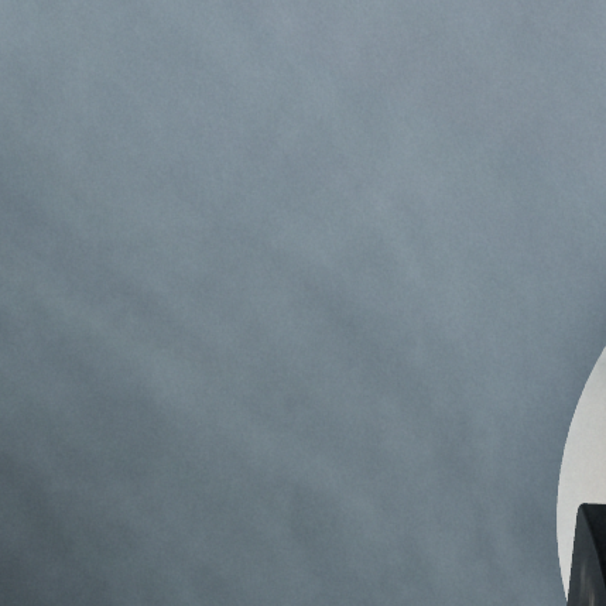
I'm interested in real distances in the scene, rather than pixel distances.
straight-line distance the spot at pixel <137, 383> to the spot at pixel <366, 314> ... 4.0 cm
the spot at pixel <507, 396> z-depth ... 26.3 cm
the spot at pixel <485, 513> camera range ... 26.6 cm
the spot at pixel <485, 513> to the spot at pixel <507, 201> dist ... 5.1 cm
